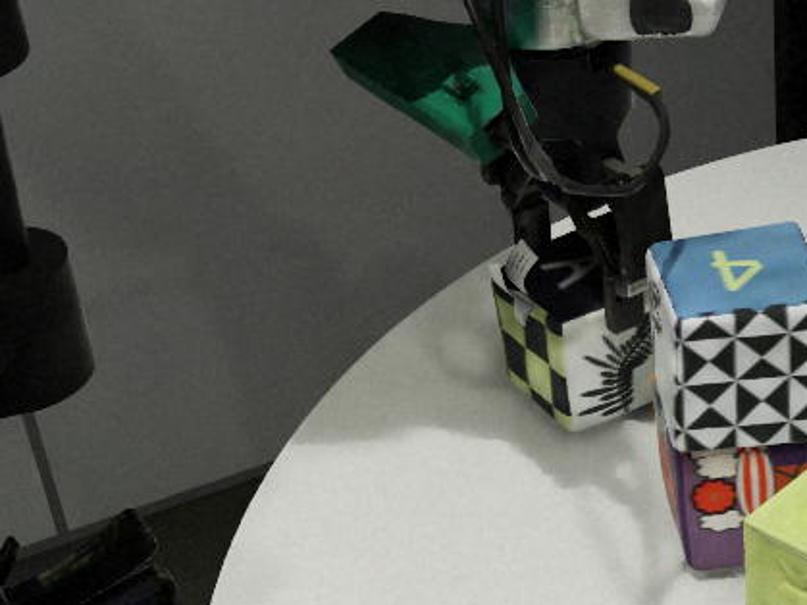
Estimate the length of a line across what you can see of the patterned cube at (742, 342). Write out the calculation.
True size ≈ 10.4 cm
Edges: (733, 231), (752, 446)
Apparent size = √((752 − 733)² + (446 − 231)²) = 216 px
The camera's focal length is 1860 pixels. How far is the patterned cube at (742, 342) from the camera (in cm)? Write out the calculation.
Distance = focal length × true size / apparent size = 1860 × 10.4 / 216 = 89.6 cm
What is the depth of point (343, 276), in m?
2.153
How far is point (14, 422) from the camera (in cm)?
204.7
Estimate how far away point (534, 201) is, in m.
1.049
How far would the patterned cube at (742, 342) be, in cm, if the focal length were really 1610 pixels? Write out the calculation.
Distance = focal length × true size / apparent size = 1610 × 10.4 / 216 = 77.5 cm
